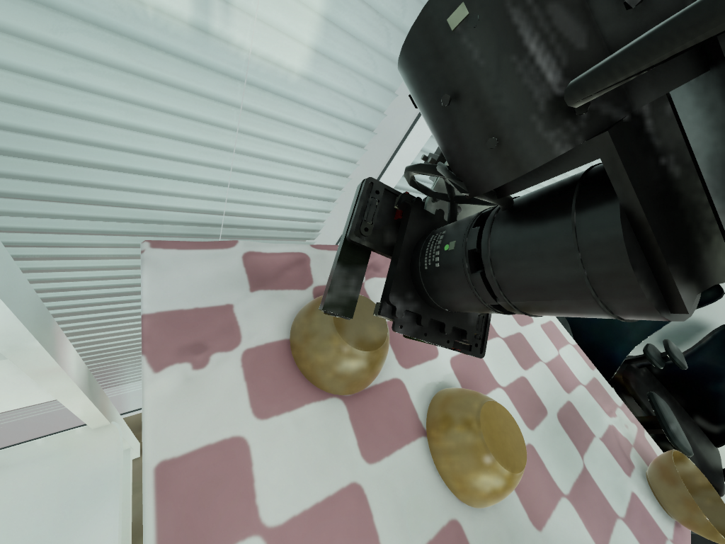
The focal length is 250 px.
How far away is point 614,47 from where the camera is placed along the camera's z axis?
0.066m

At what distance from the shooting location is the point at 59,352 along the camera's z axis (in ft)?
0.748

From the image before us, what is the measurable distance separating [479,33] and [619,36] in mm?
34

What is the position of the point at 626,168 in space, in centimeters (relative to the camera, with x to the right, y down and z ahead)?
(7.1, -2.8, 6.7)

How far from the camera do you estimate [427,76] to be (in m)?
0.084

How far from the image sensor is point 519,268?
0.323ft

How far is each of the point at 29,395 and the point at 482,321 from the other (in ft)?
1.488

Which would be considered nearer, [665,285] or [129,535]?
[665,285]

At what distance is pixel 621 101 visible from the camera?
68 millimetres

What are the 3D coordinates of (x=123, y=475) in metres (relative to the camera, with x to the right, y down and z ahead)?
(-0.506, 0.431, 0.534)

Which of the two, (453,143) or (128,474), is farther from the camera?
(128,474)

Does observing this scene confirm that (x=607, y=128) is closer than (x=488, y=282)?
Yes

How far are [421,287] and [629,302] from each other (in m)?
0.093

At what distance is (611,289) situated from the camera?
7.7cm

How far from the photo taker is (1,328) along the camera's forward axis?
0.170 meters

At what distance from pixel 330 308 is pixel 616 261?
134mm

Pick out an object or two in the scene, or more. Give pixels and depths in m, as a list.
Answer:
- brown bowl (687, 501): 0.382 m

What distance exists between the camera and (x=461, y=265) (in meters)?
0.124
